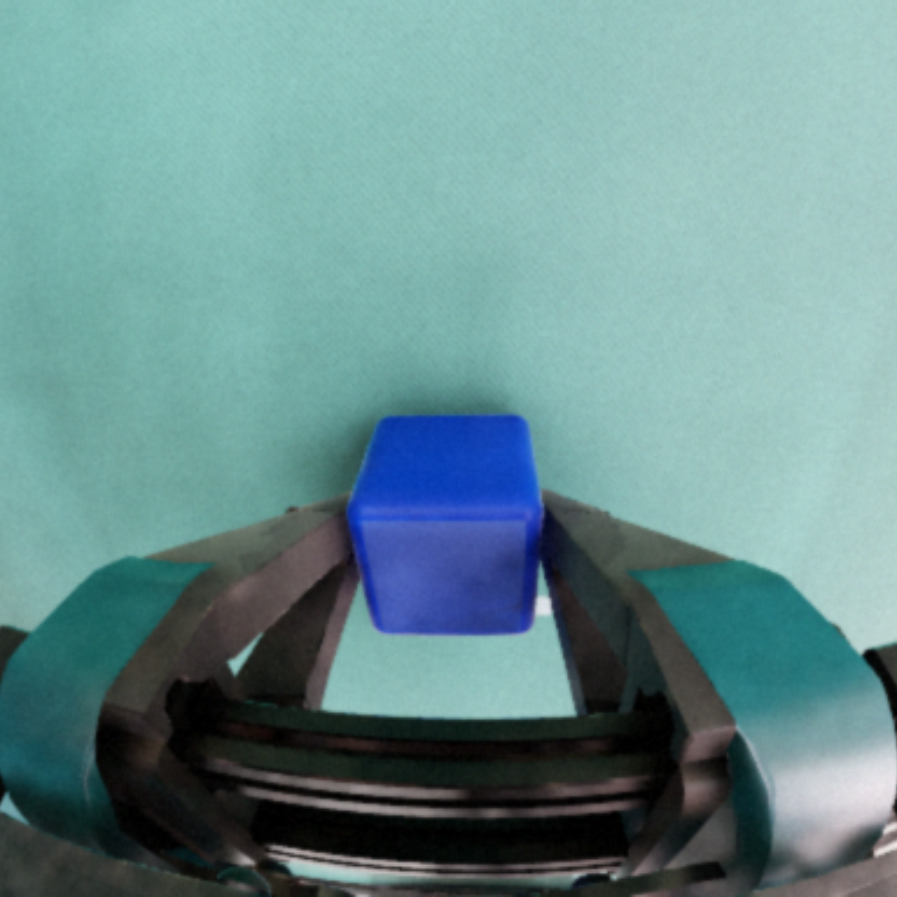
Does the blue block measure less than 8 centimetres from side to side? Answer yes or no.
Answer:
Yes
distance camera the blue block
Answer:
About 10.0 centimetres
